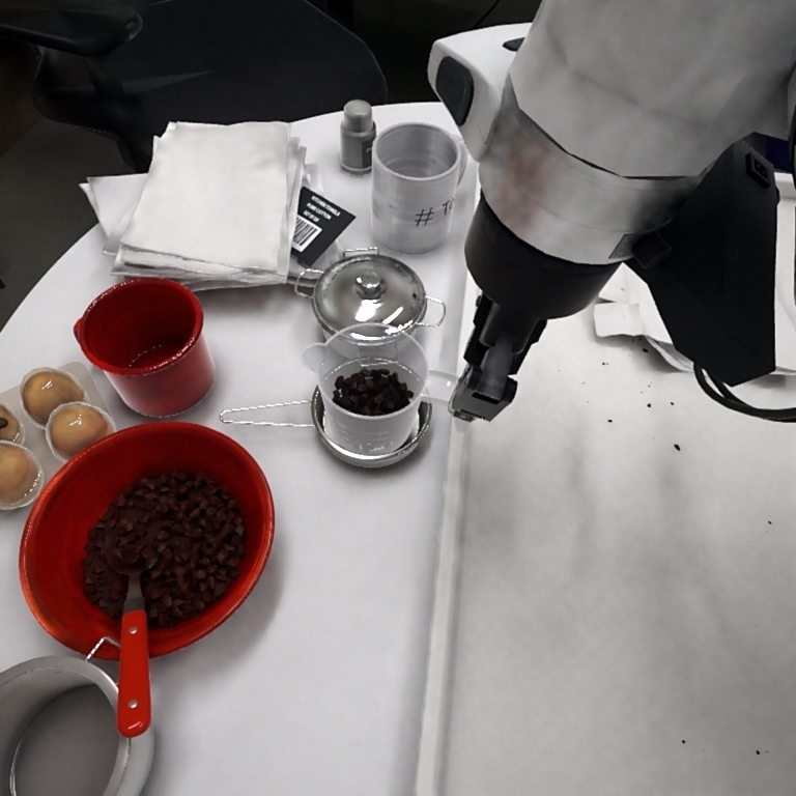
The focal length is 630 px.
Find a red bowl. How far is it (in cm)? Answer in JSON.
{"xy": [80, 486], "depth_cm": 44.5}
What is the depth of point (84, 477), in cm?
44.6
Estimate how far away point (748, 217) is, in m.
0.288
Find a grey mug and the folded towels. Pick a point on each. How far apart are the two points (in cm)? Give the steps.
Grey mug: pixel (413, 163), depth ≈ 62.7 cm
Folded towels: pixel (206, 207), depth ≈ 55.7 cm
Offset across the image ≈ 19.7 cm
Depth offset = 62.7 - 55.7 = 7.0 cm
Distance = √(offset across the image² + depth offset²) = √(19.7² + 7.0²) = 20.9 cm
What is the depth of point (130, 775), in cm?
35.8
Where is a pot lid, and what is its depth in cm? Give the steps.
Position in the image: (396, 285)
Edges: (314, 292), (424, 292)
Apparent size = 424 - 314 = 110 px
True size ≈ 9.6 cm
Distance from the camera = focal length · true size / apparent size = 630 · 9.6 / 110 = 55.0 cm
